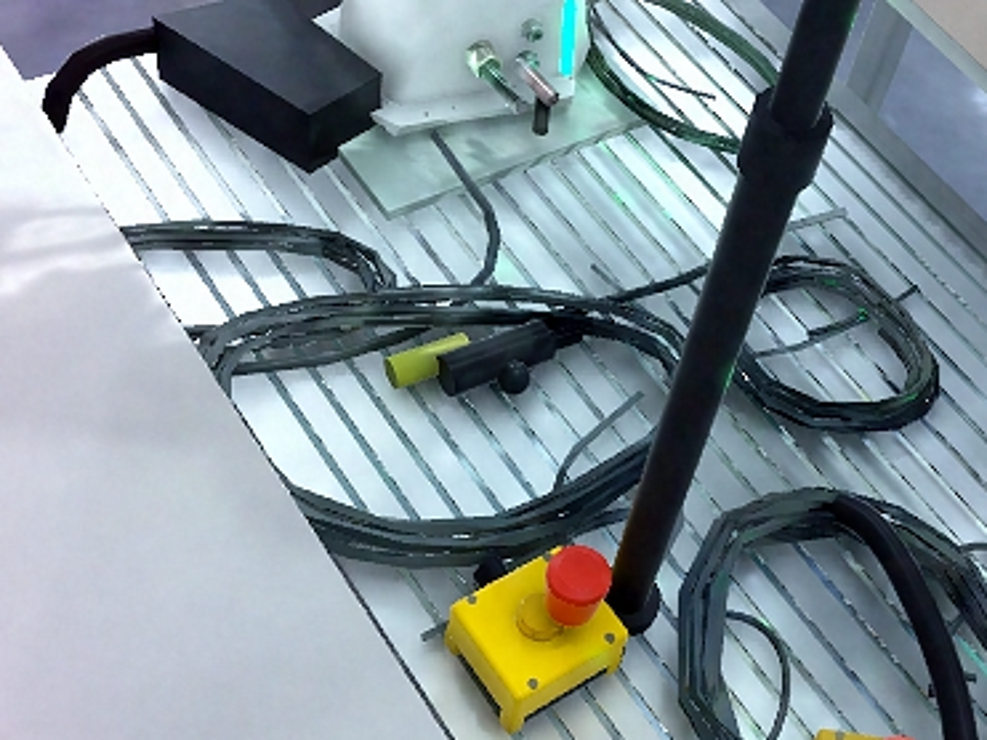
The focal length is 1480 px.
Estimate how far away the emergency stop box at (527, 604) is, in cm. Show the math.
True span ≈ 9.6 cm
Opposite edges: (498, 556), (578, 688)
Span in the image = √((578 − 498)² + (688 − 556)²) = 154 px
Distance = focal length × true span / span in the image = 1480 × 9.6 / 154 = 92.3 cm
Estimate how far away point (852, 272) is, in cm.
110.2
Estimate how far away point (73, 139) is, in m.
1.073
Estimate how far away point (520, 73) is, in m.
1.121
